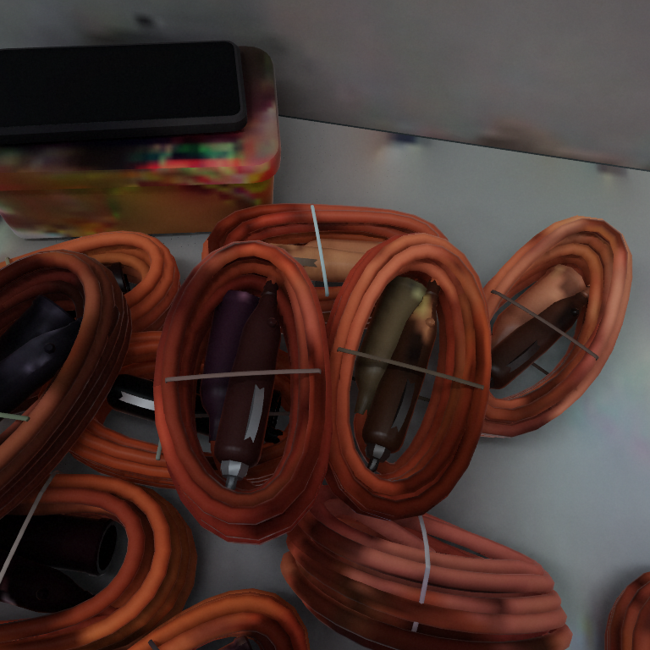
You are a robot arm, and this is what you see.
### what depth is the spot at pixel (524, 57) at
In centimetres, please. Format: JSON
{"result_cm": 38.2}

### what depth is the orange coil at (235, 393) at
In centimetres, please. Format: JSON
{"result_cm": 24.8}

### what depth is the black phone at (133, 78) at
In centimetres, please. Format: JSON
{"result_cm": 34.4}

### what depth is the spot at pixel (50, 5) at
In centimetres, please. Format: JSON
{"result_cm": 39.9}

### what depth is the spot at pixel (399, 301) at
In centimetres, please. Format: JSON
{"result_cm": 29.2}

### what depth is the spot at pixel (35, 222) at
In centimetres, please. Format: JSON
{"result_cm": 36.0}

